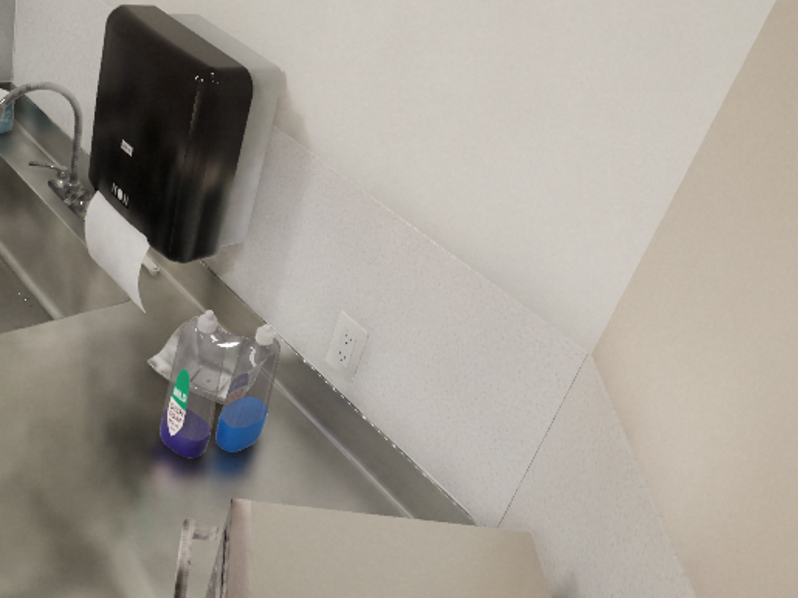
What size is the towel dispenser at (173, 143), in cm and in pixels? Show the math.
Actual size ≈ 43.4 cm
Edge pixels: (151, 247), (201, 16)
Size in pixels = √((201 - 151)² + (247 - 16)²) = 236 px
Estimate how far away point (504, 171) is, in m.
1.10
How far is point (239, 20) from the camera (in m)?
1.44
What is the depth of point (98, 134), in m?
1.47
